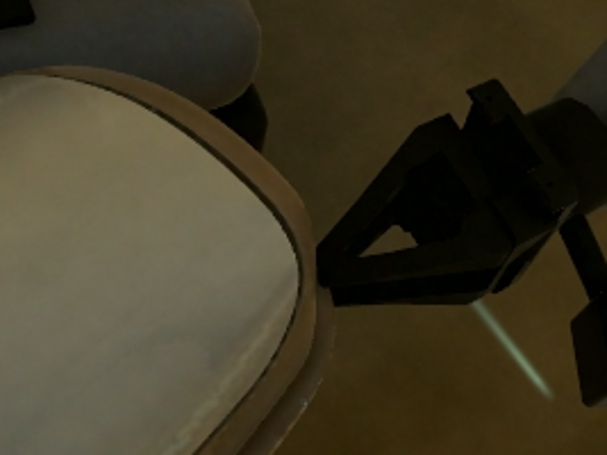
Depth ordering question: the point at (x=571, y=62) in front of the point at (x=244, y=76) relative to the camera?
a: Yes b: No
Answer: b
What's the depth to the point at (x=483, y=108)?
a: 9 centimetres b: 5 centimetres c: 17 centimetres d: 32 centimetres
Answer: d
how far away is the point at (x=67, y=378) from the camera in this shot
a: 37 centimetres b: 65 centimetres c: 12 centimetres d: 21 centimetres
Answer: d
